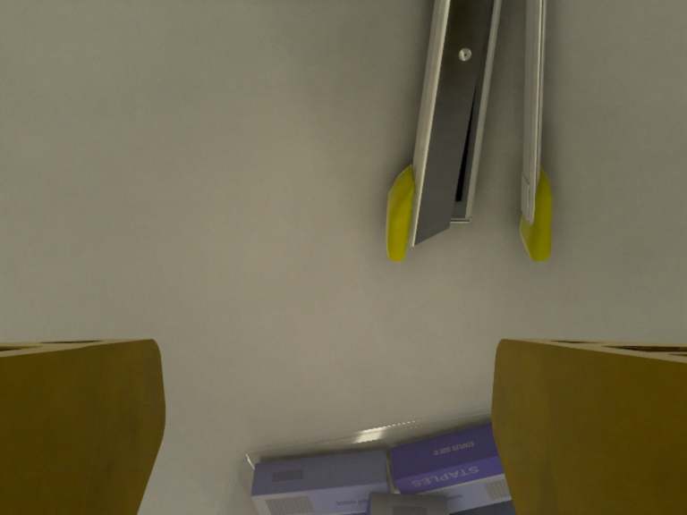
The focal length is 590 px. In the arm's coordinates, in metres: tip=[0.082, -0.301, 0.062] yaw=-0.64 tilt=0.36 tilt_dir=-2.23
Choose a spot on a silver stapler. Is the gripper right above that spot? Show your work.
Silver stapler: pixel (411, 206)
Going straight down, the gripper lands at: (336, 138)
Error right in the picture ≈ 0.018 m
Error up in the picture ≈ -0.010 m
Picture right, in the arm's axes = (cos(yaw), sin(yaw)) = (cos(-0.64), sin(-0.64)) = (0.802, -0.597)
Picture up, in the arm's axes = (-sin(yaw), cos(yaw)) = (0.597, 0.802)
Move = error right × picture right + error up × picture up = 0.018 × (0.802, -0.597) + (-0.010) × (0.597, 0.802) = (0.008, -0.019) m
Goal = tip + move = (0.082, -0.301) + (0.008, -0.019) = (0.090, -0.320) m
Length of the move = √(0.008² + (-0.019)²) = 0.021 m
Lined up (within 0.02 m)? 0.021 ≥ 0.02, so no
